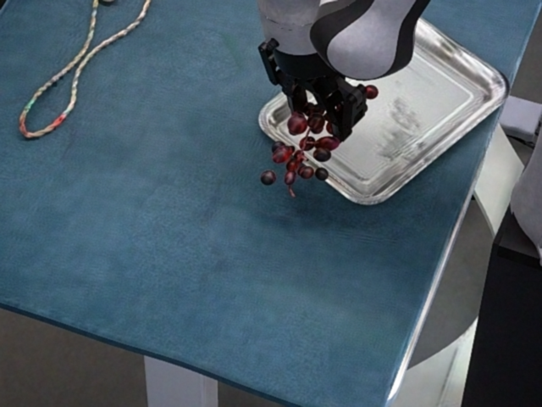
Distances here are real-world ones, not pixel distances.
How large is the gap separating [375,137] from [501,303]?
24.2 cm

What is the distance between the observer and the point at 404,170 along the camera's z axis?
2035 millimetres

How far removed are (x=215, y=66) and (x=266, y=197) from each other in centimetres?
20.4

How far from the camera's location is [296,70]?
6.115 ft

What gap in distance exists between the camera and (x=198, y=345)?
1.895 metres

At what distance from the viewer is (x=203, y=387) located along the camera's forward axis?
2.212m

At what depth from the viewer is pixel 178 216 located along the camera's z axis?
1.996 meters

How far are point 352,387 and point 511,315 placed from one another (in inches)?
11.52

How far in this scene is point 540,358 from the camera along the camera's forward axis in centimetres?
211.8

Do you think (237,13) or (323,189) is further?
(237,13)

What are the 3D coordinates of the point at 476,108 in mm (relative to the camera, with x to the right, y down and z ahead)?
(242, -111, 2094)

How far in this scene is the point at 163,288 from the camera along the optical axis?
193.8 centimetres

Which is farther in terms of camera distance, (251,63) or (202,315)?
(251,63)

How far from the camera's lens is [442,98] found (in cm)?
210.2

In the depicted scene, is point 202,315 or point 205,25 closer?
point 202,315

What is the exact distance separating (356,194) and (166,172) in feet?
0.721

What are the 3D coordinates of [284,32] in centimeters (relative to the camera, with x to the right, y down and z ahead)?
(1.3, -17.3, 180.8)

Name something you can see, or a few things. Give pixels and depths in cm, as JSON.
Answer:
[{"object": "cord", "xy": [131, 26], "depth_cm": 215.8}]
